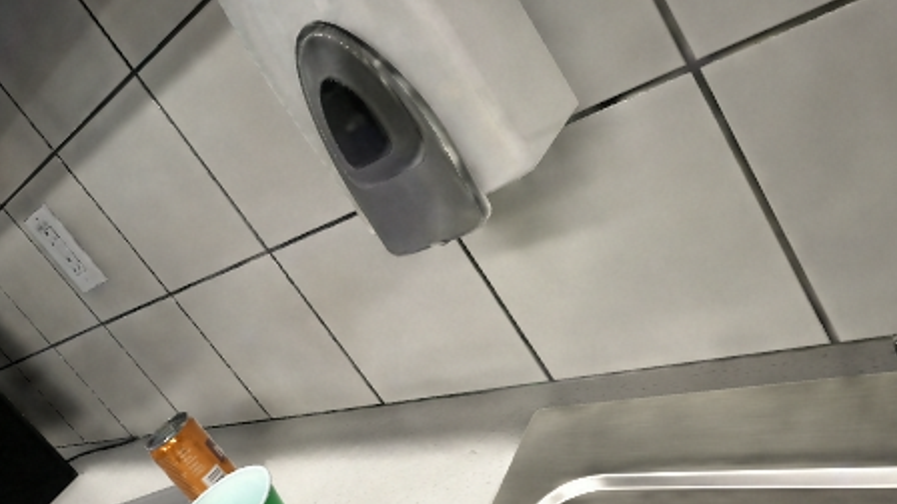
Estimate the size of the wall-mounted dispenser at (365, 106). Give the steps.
Actual size ≈ 14.1 cm
Opposite edges: (314, 20), (448, 243)
Size in pixels = √((448 − 314)² + (243 − 20)²) = 260 px
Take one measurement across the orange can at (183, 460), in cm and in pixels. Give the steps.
Actual size ≈ 5.6 cm
Opposite edges: (166, 475), (210, 438)
Size in pixels = √((210 − 166)² + (475 − 438)²) = 57 px
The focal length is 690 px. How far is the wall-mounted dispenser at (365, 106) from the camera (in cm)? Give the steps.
Distance = focal length × actual size / size in pixels = 690 × 14.1 / 260 = 37.4 cm
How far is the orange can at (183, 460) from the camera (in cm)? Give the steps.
Distance = focal length × actual size / size in pixels = 690 × 5.6 / 57 = 67.8 cm
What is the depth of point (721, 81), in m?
0.372
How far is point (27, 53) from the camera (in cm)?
67.7
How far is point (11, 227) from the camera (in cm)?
92.1
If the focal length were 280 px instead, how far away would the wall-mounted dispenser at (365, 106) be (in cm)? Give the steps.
Distance = focal length × actual size / size in pixels = 280 × 14.1 / 260 = 15.2 cm
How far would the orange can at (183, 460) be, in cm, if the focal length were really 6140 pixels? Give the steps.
Distance = focal length × actual size / size in pixels = 6140 × 5.6 / 57 = 603.2 cm
